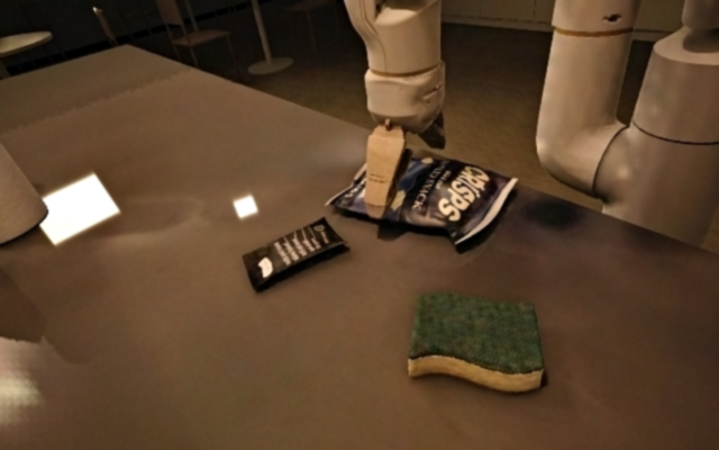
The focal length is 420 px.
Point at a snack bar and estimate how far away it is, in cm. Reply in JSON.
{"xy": [314, 239], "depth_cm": 51.0}
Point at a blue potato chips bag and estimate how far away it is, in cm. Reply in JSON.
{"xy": [419, 194], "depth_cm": 52.4}
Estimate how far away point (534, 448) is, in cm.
30.6
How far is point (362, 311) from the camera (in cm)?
43.0
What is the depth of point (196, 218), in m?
0.609
